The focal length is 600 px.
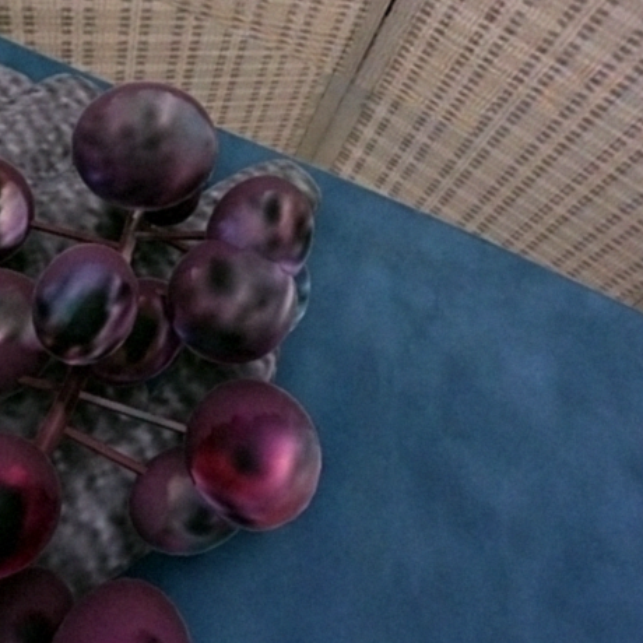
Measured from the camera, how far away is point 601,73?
699 millimetres

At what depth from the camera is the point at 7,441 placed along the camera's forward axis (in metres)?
0.071

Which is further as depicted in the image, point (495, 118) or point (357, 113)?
point (357, 113)

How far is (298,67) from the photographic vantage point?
79.0 cm

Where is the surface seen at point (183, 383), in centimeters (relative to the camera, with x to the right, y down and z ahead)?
(-2.6, 1.1, 11.0)

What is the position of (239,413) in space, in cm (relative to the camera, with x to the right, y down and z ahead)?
(-1.2, 1.3, 8.7)

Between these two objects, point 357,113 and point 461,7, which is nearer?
point 461,7

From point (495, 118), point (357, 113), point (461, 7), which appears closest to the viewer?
point (461, 7)

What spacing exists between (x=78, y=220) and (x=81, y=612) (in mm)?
77

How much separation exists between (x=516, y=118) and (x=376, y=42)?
207 mm

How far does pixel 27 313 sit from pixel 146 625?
4.6 centimetres

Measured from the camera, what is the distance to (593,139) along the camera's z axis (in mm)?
762

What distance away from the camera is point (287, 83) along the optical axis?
81.0 cm

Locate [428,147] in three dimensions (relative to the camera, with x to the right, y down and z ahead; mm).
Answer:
(153, -256, 878)

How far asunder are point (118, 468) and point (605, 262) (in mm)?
902

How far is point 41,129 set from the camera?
12.2 centimetres

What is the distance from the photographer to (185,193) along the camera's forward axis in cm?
8.7

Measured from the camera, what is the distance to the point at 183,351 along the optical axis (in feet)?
0.376

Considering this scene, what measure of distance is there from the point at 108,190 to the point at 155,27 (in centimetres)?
66.9

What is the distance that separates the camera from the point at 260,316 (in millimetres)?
85

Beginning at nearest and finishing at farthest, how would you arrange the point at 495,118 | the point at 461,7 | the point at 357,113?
the point at 461,7
the point at 495,118
the point at 357,113

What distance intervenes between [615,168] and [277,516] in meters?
0.811
